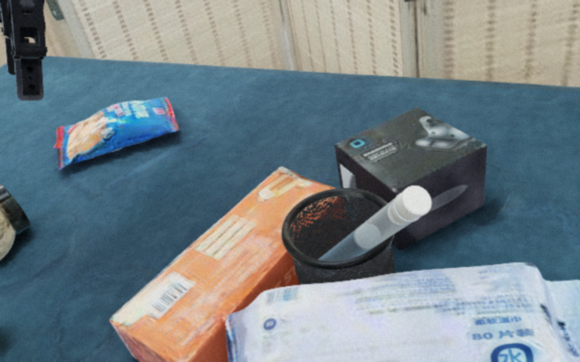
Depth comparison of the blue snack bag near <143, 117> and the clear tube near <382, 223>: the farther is the blue snack bag.
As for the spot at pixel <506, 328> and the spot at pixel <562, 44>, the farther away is the spot at pixel <562, 44>.
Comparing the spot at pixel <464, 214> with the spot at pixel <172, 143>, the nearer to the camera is the spot at pixel <464, 214>.
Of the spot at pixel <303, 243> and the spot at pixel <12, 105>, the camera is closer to the spot at pixel <303, 243>.
